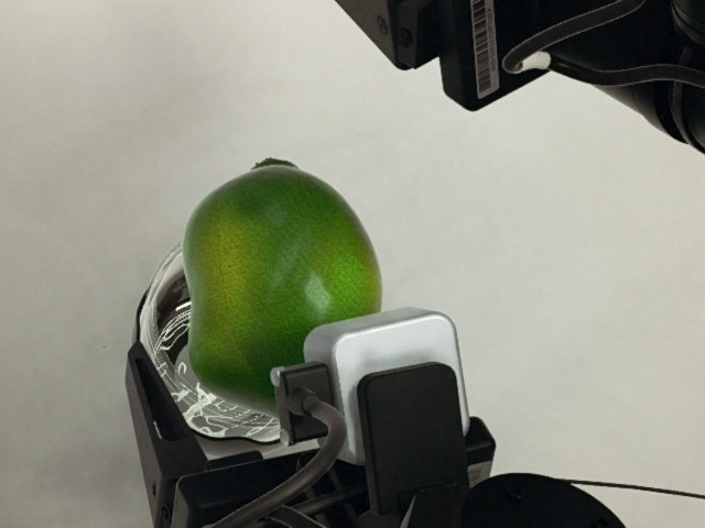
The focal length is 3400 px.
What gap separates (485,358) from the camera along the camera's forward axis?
51.00 inches

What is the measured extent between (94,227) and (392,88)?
0.449ft

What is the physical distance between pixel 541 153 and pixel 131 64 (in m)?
0.165

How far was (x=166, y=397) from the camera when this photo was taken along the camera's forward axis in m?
1.123

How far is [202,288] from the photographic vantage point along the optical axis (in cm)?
111.0

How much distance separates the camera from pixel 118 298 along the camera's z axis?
4.160ft

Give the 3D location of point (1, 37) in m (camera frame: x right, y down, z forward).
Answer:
(-0.134, -0.086, 1.299)

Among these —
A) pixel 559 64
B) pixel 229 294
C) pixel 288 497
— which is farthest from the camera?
pixel 229 294

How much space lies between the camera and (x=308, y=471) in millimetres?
950

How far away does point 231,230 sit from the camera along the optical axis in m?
1.104

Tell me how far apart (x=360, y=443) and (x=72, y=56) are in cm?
32.8

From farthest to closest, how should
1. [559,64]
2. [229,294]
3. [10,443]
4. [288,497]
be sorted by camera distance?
1. [10,443]
2. [229,294]
3. [559,64]
4. [288,497]

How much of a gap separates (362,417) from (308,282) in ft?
0.290

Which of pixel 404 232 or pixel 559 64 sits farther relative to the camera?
pixel 404 232

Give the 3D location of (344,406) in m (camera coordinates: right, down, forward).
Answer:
(-0.002, 0.043, 1.022)

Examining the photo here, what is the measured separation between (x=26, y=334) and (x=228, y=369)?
0.555 feet

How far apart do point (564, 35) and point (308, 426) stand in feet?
0.463

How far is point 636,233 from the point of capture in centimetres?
133.3

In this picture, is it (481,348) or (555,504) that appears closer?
(555,504)

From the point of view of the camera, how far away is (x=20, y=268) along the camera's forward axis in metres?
1.263

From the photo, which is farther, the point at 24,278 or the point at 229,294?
the point at 24,278

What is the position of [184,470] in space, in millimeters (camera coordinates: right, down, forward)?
(-54, 66, 1095)

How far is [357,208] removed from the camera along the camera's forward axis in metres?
1.307
